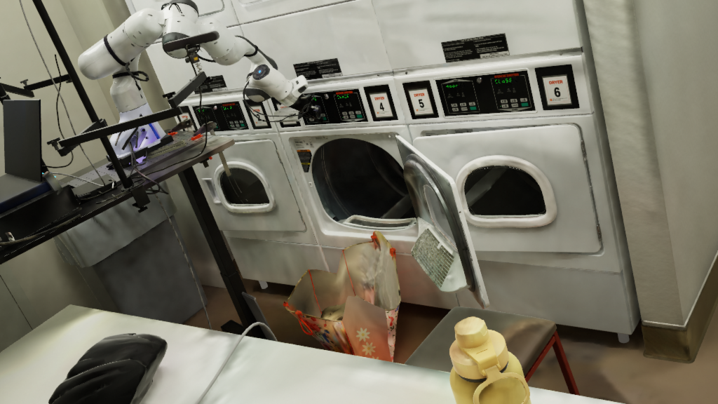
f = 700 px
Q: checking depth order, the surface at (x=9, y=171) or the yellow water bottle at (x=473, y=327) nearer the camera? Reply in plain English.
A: Comparing the surface at (x=9, y=171) and the yellow water bottle at (x=473, y=327), the smaller distance from the camera belongs to the yellow water bottle at (x=473, y=327).
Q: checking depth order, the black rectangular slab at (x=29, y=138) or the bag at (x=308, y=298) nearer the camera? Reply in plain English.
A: Comparing the black rectangular slab at (x=29, y=138) and the bag at (x=308, y=298), the smaller distance from the camera belongs to the black rectangular slab.
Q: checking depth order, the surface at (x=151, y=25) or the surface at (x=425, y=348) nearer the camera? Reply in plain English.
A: Comparing the surface at (x=151, y=25) and the surface at (x=425, y=348), the smaller distance from the camera belongs to the surface at (x=425, y=348).
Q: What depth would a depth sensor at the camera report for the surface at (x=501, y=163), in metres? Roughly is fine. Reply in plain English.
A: Along the camera's viewing axis, the surface at (x=501, y=163) is 2.3 metres out.
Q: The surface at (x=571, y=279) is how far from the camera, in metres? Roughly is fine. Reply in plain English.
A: Measured from the camera, the surface at (x=571, y=279) is 2.4 metres away.
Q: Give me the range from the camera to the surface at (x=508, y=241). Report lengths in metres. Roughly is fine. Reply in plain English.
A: From the look of it, the surface at (x=508, y=241) is 2.5 metres from the camera.
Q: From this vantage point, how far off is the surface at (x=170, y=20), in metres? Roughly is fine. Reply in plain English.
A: From where the picture was taken, the surface at (x=170, y=20) is about 2.3 metres away.
